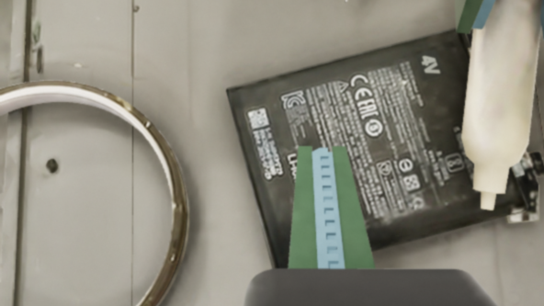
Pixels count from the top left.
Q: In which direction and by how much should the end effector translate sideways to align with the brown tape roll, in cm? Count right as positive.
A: -9.6
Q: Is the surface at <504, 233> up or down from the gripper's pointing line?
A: down
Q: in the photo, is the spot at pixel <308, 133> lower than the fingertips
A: no
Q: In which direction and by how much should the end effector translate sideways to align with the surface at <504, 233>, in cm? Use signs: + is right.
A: +6.1
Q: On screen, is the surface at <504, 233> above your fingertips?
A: no
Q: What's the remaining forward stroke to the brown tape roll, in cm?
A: 3.8
